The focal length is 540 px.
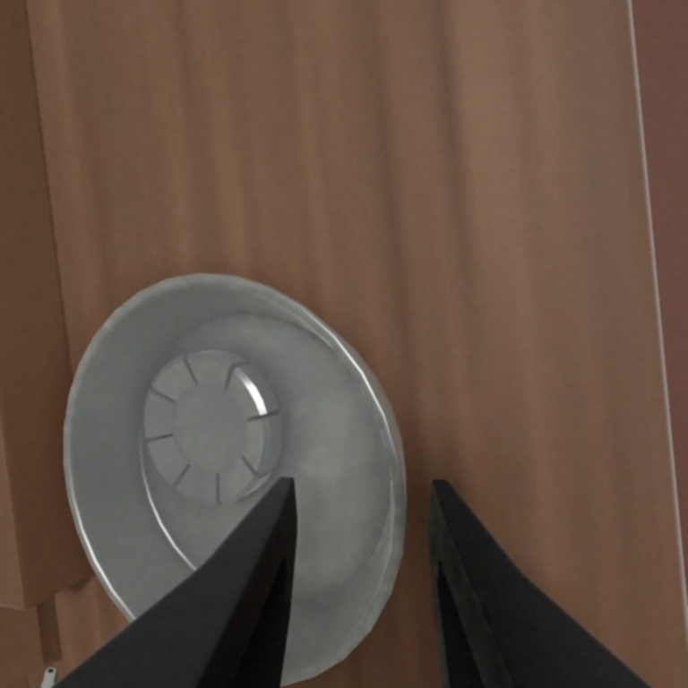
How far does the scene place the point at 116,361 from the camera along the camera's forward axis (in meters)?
0.15

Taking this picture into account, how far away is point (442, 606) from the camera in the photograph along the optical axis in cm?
9.3

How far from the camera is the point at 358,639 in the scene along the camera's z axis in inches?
4.54

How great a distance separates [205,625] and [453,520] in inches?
1.65

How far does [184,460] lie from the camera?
5.85 inches

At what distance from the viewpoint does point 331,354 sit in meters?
0.13

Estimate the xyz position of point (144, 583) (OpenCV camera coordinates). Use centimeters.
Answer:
(-5.5, 6.6, 15.0)

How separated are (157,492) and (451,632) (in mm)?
103

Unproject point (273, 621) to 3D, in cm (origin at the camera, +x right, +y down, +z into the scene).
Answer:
(-1.2, 4.7, 9.2)

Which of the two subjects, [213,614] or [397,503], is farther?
[397,503]

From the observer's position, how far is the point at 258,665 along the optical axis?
0.289ft

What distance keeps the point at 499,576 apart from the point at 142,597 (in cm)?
11.4

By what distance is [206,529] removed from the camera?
15.5 cm

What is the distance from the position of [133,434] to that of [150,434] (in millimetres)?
15

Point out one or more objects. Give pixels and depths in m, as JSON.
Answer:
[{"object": "round light grey disc", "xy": [217, 397], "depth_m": 0.143}]

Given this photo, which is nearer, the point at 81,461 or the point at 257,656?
the point at 257,656

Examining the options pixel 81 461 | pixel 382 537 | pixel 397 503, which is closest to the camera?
pixel 397 503

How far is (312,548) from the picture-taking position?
141mm
